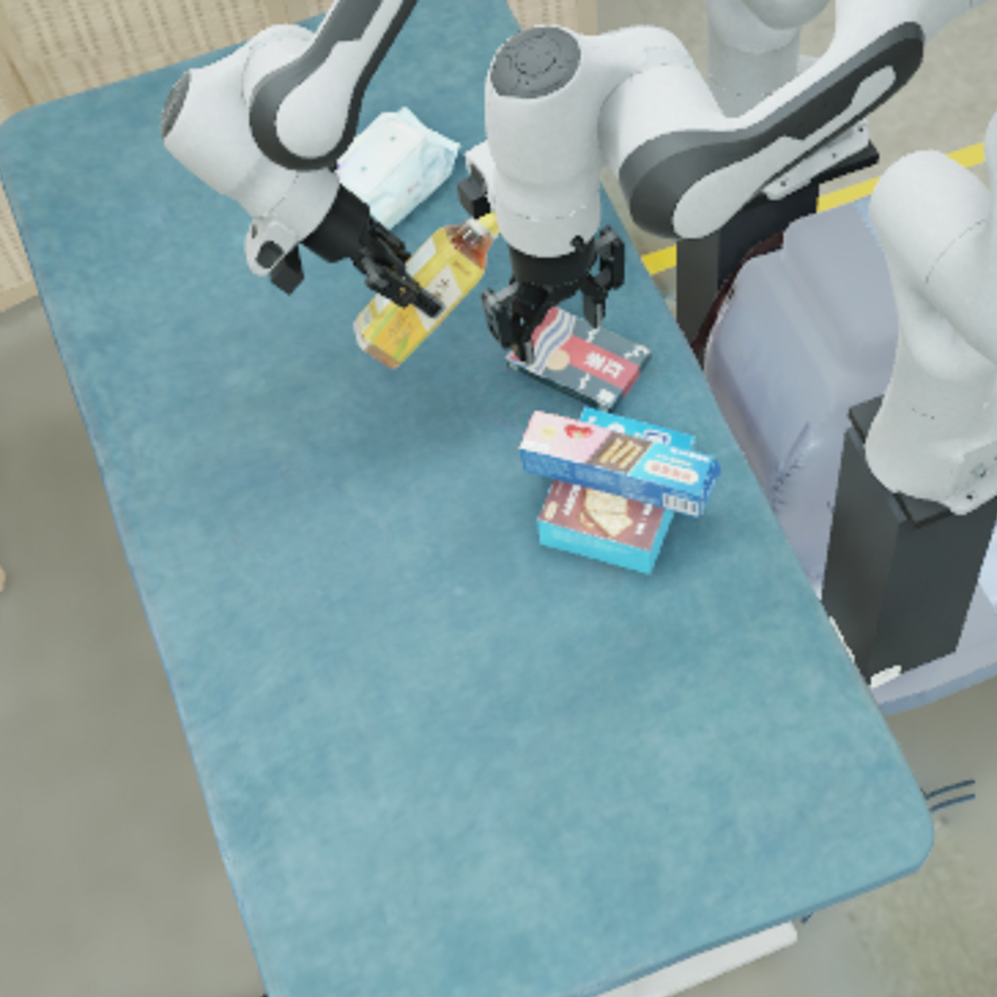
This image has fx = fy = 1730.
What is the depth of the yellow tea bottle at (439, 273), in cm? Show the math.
Physical size ~ 18.5 cm
Endpoints: (368, 352), (483, 227)
Size in pixels = sqrt((483 - 368)**2 + (352 - 227)**2) = 170 px
Depth = focal length * physical size / size in pixels = 1730 * 18.5 / 170 = 188.3 cm
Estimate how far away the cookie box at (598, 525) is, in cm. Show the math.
Physical size ~ 13.8 cm
Endpoints: (542, 510), (662, 542)
Size in pixels = sqrt((662 - 542)**2 + (542 - 510)**2) = 124 px
Depth = focal length * physical size / size in pixels = 1730 * 13.8 / 124 = 192.5 cm
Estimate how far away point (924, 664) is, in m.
2.368
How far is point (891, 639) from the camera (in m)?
2.247
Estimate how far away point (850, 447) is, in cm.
202.9
